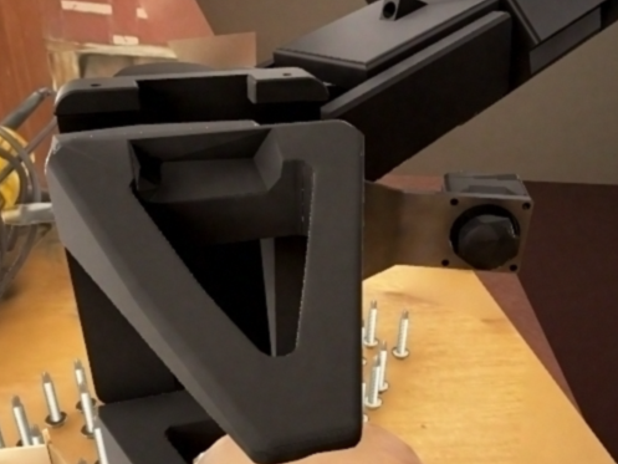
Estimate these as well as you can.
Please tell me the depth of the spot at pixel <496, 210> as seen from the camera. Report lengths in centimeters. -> 18.3 cm
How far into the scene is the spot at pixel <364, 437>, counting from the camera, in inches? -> 3.1 in
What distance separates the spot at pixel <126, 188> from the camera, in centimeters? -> 10.9 cm
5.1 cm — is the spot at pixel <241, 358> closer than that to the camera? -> no
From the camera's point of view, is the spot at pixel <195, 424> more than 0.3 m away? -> no
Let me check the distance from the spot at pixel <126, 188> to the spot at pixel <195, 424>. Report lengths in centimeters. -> 6.5 cm
